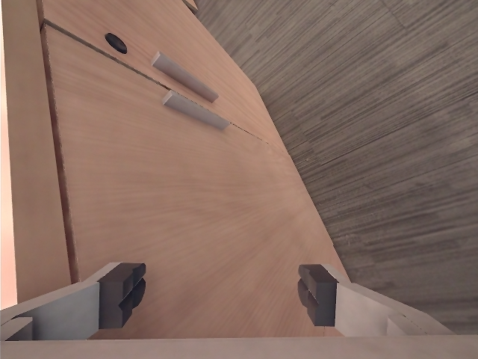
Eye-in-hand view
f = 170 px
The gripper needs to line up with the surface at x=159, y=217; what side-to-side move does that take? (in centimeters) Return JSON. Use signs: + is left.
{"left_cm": 5.9}
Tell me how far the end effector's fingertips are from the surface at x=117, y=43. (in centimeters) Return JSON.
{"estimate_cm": 26.8}
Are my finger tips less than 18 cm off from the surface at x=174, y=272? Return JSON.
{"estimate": true}
